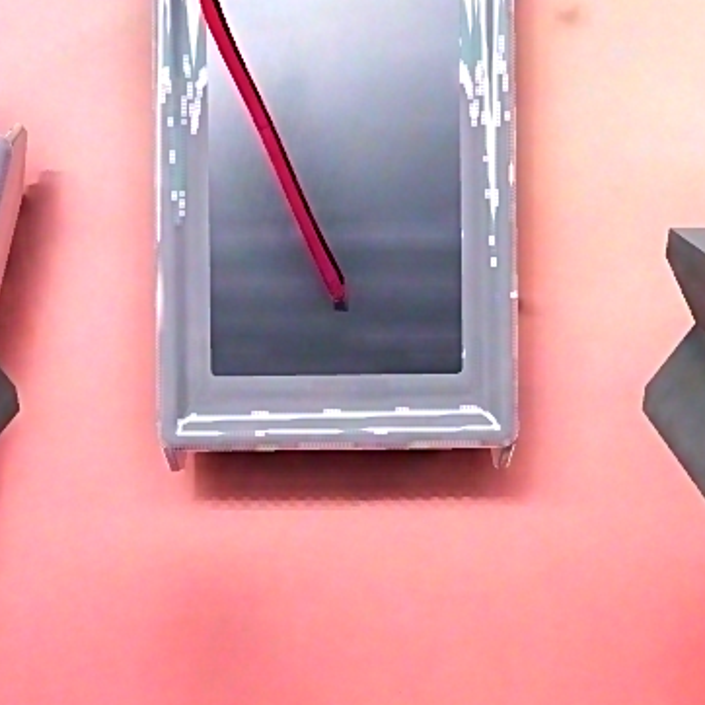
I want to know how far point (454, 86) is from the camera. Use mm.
~149 mm
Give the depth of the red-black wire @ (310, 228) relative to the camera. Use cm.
~13.7 cm
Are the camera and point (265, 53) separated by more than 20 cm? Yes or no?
no
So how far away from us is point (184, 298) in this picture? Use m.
~0.146 m
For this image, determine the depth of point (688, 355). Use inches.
~3.8 in
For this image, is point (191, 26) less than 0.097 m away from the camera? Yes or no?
no
